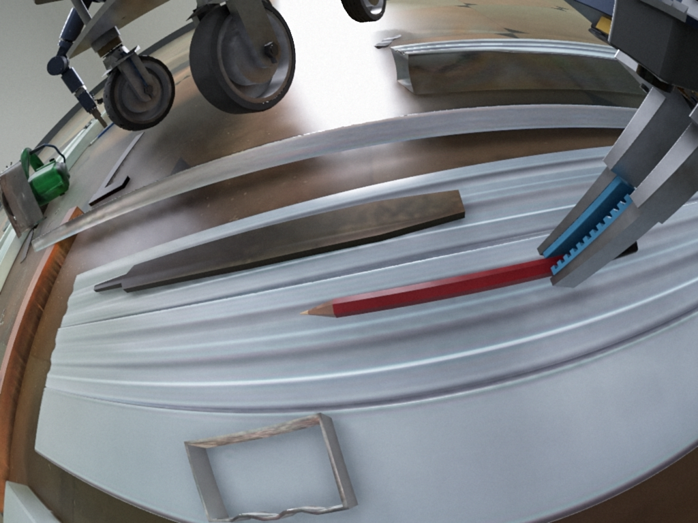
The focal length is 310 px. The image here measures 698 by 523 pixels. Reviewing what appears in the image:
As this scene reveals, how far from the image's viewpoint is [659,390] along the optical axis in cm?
8.7

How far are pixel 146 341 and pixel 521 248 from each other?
252 millimetres

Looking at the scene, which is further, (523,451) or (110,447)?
(110,447)

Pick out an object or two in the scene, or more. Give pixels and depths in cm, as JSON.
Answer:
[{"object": "long silvery strip", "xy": [144, 195], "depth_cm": 32.1}, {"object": "red pencil", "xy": [390, 298], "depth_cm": 12.3}, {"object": "black try square", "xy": [116, 185], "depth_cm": 44.6}, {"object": "dark steel file", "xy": [224, 254], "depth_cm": 20.0}, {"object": "green circular saw", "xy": [49, 178], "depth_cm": 54.6}, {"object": "molding strip", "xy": [459, 75], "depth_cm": 31.9}]

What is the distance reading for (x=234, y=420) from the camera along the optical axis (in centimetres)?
14.0

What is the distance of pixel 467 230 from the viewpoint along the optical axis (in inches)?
6.59

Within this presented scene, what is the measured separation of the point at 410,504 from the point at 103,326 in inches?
10.44

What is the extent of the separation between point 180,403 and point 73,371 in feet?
0.515

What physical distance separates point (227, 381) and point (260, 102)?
1.117ft

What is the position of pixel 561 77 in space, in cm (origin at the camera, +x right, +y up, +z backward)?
(27.5, 23.9, -28.6)

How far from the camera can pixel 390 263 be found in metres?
0.169

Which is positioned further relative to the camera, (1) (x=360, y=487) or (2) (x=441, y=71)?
(2) (x=441, y=71)

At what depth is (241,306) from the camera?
0.179 meters

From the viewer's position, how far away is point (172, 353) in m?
0.173

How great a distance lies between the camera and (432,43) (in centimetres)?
32.3

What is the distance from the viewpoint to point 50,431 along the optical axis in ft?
0.518

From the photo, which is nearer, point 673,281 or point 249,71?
point 673,281

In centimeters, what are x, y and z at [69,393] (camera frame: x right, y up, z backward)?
(-24.8, -11.7, -17.9)
